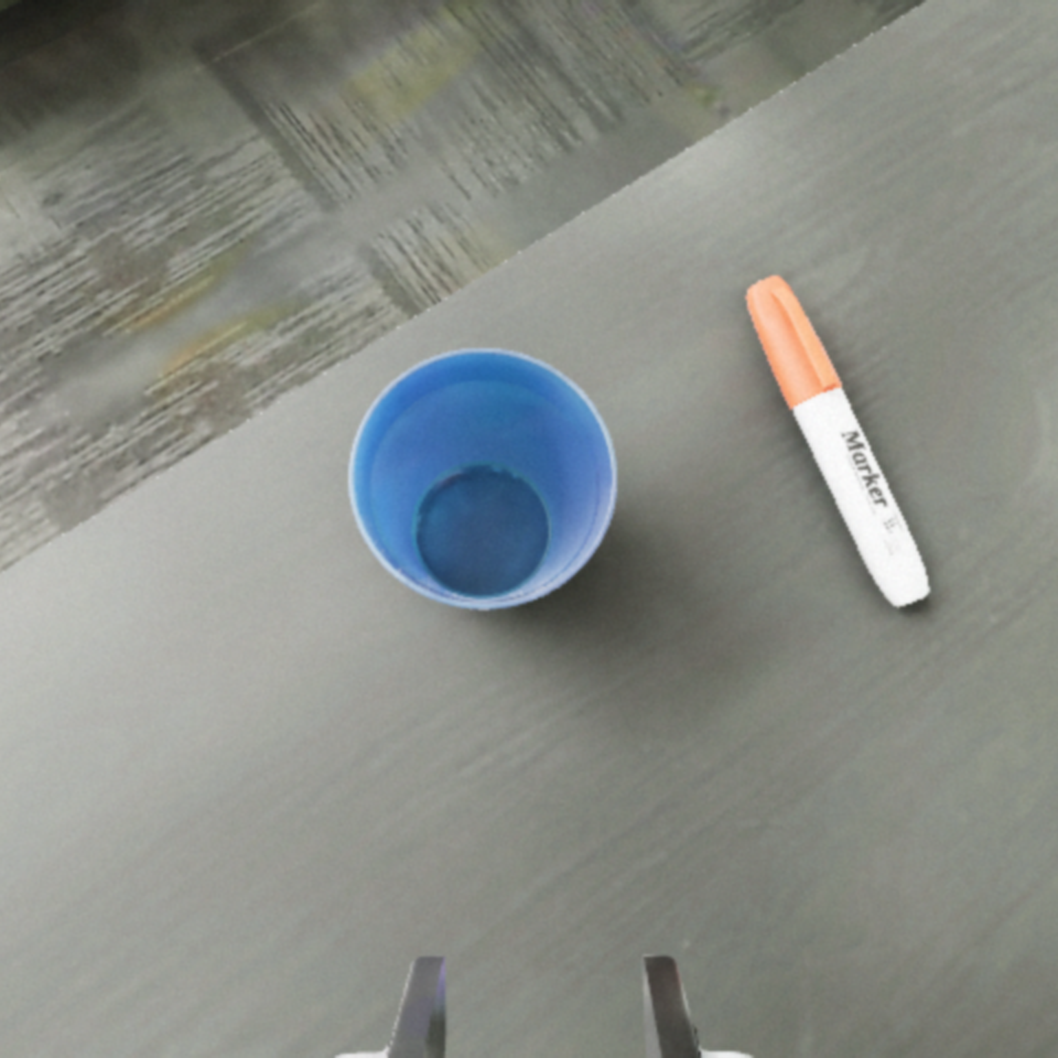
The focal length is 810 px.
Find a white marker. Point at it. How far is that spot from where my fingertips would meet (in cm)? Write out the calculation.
Where the fingertips would meet: pixel (545, 994), depth: about 17.4 cm
White marker: pixel (845, 439), depth: about 30.8 cm
Ahead = object depth - fingertip depth = 30.8 - 17.4 = 13.4 cm
Right of the fingertips: about 11.3 cm
Down from the fingertips: about -13.4 cm
Straight-line distance = sqrt(ahead^2 + right^2 + down^2) = sqrt(13.4^2 + 11.3^2 + (-13.4)^2) = 22.1 cm
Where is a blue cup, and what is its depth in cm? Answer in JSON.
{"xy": [505, 527], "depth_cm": 30.4}
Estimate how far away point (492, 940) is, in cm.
27.9
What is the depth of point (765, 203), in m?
0.344
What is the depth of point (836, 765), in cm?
30.1
